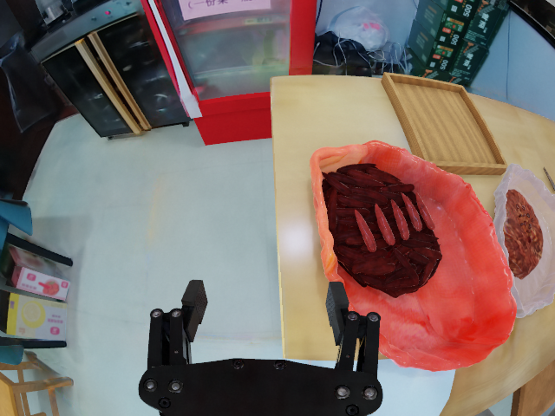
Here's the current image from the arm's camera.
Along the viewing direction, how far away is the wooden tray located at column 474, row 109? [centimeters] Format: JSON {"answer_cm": 34.3}
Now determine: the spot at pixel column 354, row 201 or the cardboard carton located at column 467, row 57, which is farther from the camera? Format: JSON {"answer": "cardboard carton located at column 467, row 57"}
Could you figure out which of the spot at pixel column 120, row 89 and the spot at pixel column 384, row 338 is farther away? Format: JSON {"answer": "spot at pixel column 120, row 89"}
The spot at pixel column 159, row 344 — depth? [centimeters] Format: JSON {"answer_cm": 8.7}
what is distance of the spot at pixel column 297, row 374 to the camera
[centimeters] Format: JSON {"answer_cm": 7.5}
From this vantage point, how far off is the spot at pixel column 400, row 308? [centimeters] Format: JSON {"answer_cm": 23.9}
